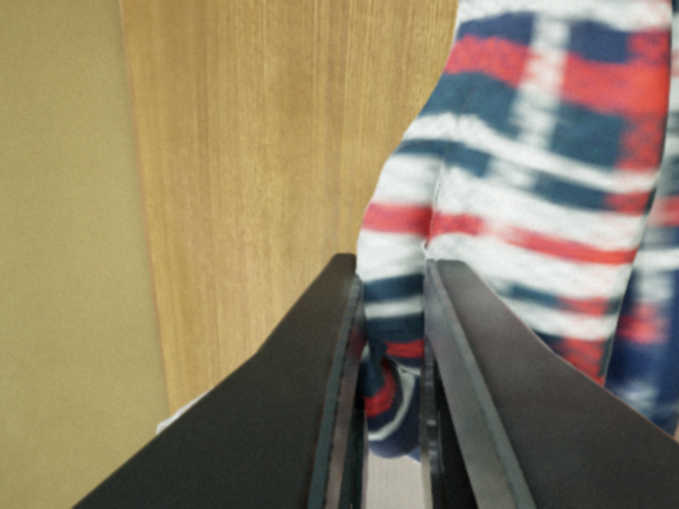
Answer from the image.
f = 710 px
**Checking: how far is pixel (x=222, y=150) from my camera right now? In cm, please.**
Around 49.4 centimetres.

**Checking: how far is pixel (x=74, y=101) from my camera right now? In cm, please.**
Around 53.0 centimetres.

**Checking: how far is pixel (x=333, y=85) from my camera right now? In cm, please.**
Around 39.5 centimetres.

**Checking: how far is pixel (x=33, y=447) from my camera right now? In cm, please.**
Around 60.9 centimetres.

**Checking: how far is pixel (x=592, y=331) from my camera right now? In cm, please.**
Around 8.4 centimetres.

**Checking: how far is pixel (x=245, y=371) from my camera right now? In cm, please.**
Around 6.1 centimetres.

